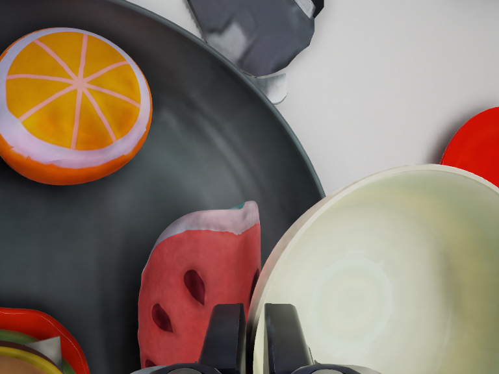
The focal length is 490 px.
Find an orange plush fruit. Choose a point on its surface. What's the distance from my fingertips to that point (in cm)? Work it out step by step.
Where the fingertips would meet: pixel (253, 349), depth ≈ 10.9 cm
Orange plush fruit: pixel (60, 84), depth ≈ 15.8 cm
Forward = object depth - fingertip depth = 15.8 - 10.9 = 4.9 cm
Right of the fingertips ≈ -6.2 cm
Down from the fingertips ≈ -6.9 cm
Straight-line distance = √(forward² + right² + down²) = √(4.9² + (-6.2)² + (-6.9)²) = 10.5 cm
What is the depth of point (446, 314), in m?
0.14
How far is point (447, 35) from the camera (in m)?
0.27
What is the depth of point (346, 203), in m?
0.13
